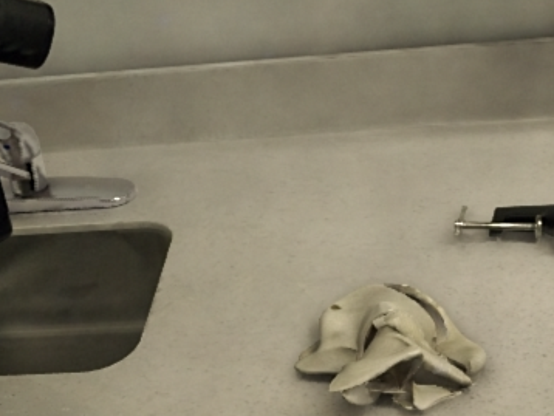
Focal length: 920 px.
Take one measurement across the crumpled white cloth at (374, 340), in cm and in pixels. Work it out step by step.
Physical span ~ 13.9 cm
Edge pixels: (321, 312), (462, 388)
Span in pixels = sqrt((462 - 321)**2 + (388 - 312)**2) = 160 px
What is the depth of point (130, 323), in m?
1.100
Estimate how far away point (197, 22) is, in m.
1.148
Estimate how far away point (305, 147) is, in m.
1.158
